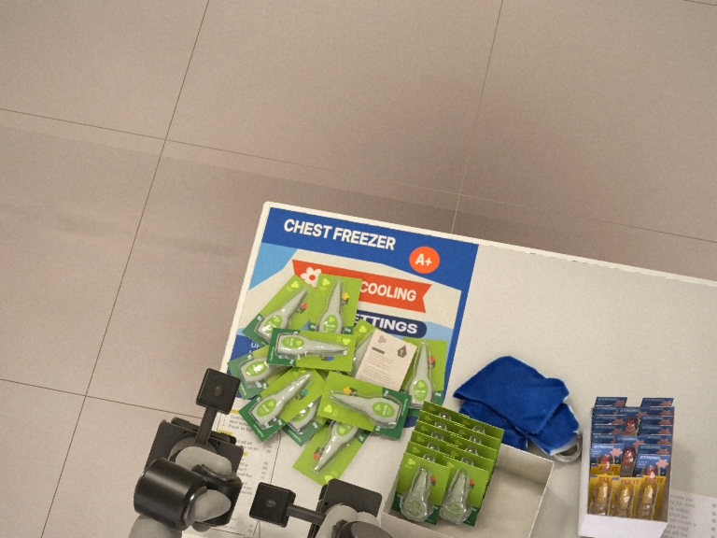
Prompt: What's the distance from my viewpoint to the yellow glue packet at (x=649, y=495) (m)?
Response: 1.88 m

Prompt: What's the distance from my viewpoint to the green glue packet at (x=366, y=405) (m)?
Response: 1.98 m

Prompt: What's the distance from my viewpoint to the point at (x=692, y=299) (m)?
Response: 2.09 m

